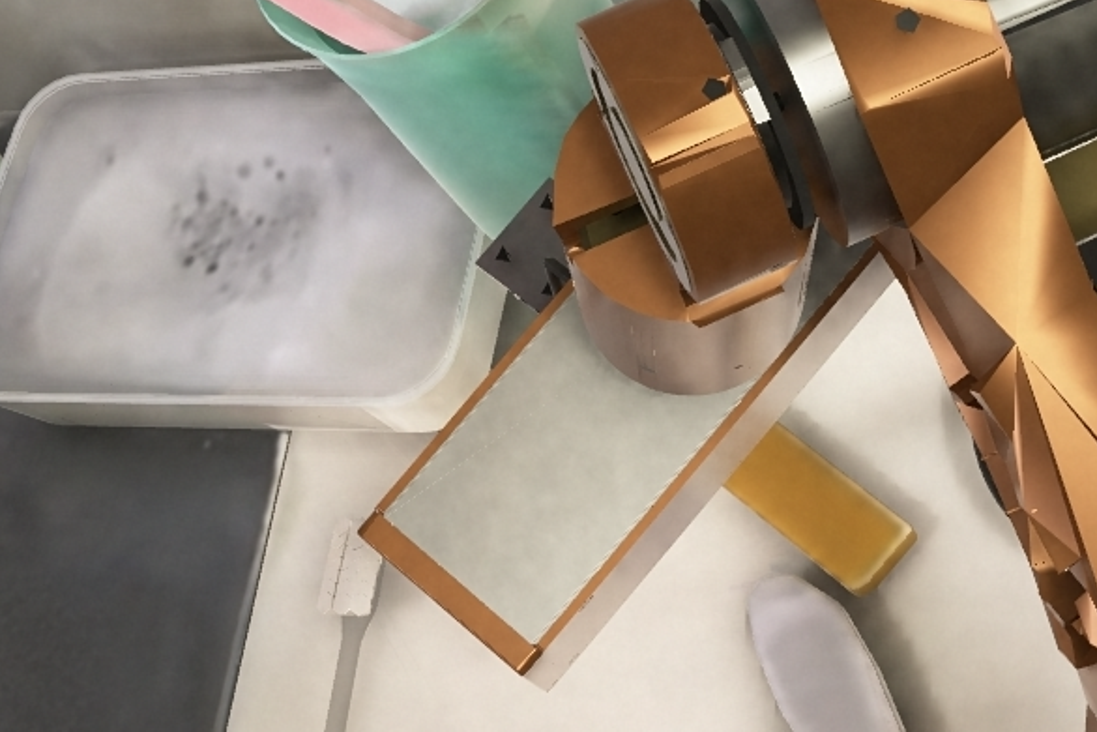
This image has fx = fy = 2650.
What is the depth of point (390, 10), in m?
0.618
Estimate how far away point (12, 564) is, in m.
0.817
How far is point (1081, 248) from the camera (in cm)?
68.2
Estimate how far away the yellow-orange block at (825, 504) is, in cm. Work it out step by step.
True span ≈ 2.3 cm
Opposite edges: (793, 544), (848, 477)
Apparent span = sqrt((848 - 793)^2 + (544 - 477)^2) = 87 px
Distance from the camera = focal length * true span / apparent span = 2650 * 2.3 / 87 = 70.1 cm
